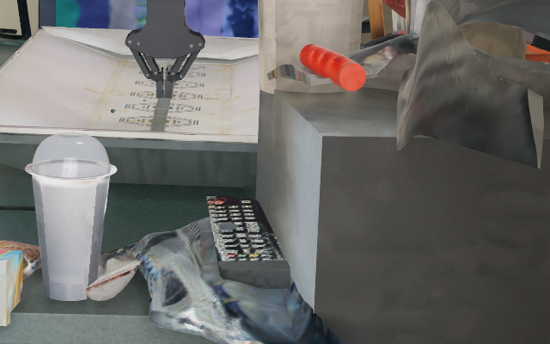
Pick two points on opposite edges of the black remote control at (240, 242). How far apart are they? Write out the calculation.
True size ≈ 4.7 cm
Edges: (214, 247), (274, 236)
Size in the image = √((274 - 214)² + (247 - 236)²) = 61 px
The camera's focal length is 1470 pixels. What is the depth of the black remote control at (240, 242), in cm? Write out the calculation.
Distance from the camera = focal length × true size / size in the image = 1470 × 4.7 / 61 = 113.3 cm
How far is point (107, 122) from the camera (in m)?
1.68
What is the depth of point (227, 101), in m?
1.84
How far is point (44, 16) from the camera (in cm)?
231.0
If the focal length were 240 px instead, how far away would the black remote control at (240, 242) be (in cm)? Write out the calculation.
Distance from the camera = focal length × true size / size in the image = 240 × 4.7 / 61 = 18.5 cm
